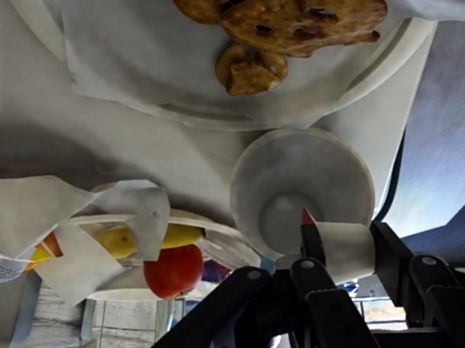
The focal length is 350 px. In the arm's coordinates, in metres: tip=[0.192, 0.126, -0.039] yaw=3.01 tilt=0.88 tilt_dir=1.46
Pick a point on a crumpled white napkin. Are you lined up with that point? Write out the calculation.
Crumpled white napkin: at (47, 203)
Going straight down, the gripper lands at: (338, 223)
Gap right in the picture: about -0.166 m
Gap up in the picture: about -0.032 m, ignoring height (the point only appears above the landing spot because of the viewpoint)
Picture right, in the arm's axes = (cos(yaw), sin(yaw)) = (cos(3.01), sin(3.01)) = (-0.991, 0.131)
Picture up, in the arm's axes = (-sin(yaw), cos(yaw)) = (-0.131, -0.991)
Move = gap right * picture right + gap up * picture up = -0.166 * (-0.991, 0.131) + (-0.032) * (-0.131, -0.991) = (0.169, 0.010) m
Goal = tip + move = (0.192, 0.126) + (0.169, 0.010) = (0.361, 0.136) m
Length of the move = sqrt(0.169^2 + 0.010^2) = 0.169 m
Lined up (within 0.02 m)? 0.169 >= 0.02, so no
